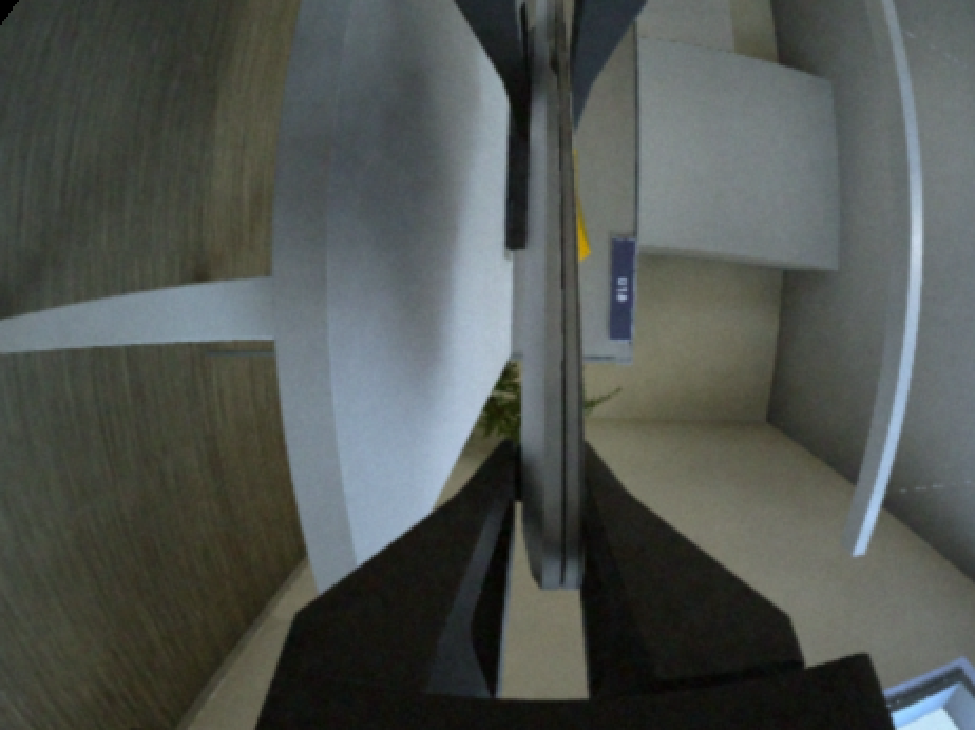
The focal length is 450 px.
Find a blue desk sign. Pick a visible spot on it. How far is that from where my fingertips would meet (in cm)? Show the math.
Where the fingertips would meet: pixel (545, 458), depth ≈ 11.7 cm
Blue desk sign: pixel (623, 298), depth ≈ 93.8 cm
Forward = object depth − fingertip depth = 93.8 − 11.7 = 82.1 cm
Right of the fingertips ≈ 17.7 cm
Down from the fingertips ≈ -21.8 cm
Distance = √(forward² + right² + down²) = √(82.1² + 17.7² + (-21.8)²) = 86.8 cm
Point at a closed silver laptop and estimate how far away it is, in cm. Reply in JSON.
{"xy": [560, 511], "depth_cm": 7.9}
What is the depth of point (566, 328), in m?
0.09
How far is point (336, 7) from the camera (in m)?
0.11
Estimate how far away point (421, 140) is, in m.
0.23
